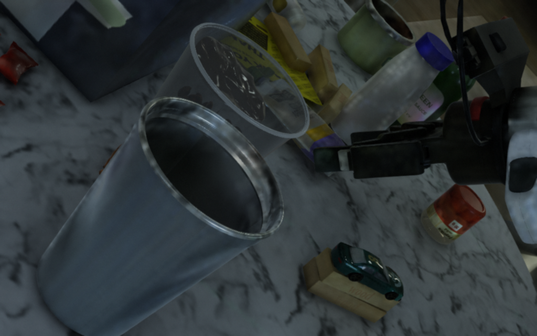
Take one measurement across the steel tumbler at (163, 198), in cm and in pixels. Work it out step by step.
Real size: about 14.3 cm
Edges: (37, 282), (250, 142)
Size in pixels = sqrt((250 - 37)^2 + (282 - 142)^2) = 255 px
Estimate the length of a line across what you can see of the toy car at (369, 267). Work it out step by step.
Real size: about 2.4 cm
Edges: (362, 283), (375, 256)
Size in pixels = sqrt((375 - 362)^2 + (283 - 256)^2) = 30 px
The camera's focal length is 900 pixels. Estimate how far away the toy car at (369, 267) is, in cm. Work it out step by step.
Depth = focal length * real size / size in pixels = 900 * 2.4 / 30 = 72.0 cm
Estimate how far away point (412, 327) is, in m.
0.770
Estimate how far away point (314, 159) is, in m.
0.798
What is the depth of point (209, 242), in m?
0.448
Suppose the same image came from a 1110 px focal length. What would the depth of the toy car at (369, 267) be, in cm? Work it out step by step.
Depth = focal length * real size / size in pixels = 1110 * 2.4 / 30 = 88.8 cm
